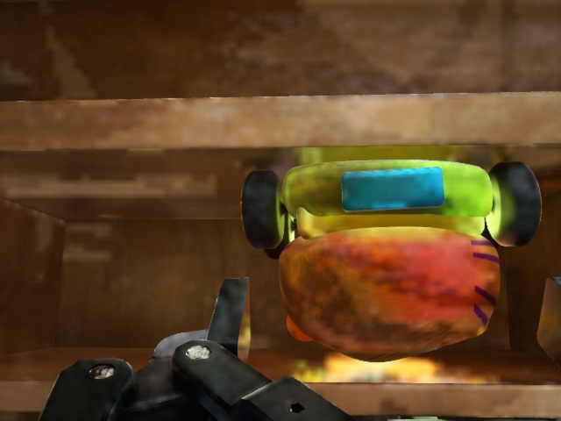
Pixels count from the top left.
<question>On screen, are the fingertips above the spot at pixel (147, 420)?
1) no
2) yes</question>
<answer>2)</answer>
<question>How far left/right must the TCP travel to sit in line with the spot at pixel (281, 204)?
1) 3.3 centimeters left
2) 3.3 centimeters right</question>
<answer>1)</answer>
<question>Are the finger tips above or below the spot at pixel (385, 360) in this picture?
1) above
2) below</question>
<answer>1)</answer>
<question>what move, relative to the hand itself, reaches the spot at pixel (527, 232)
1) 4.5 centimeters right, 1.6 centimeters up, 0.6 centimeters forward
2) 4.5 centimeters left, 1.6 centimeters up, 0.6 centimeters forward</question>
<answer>1)</answer>
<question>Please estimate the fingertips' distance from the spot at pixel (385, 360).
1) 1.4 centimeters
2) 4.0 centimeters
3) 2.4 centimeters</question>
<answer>2)</answer>
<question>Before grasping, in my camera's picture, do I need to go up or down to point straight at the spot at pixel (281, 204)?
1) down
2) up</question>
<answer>2)</answer>
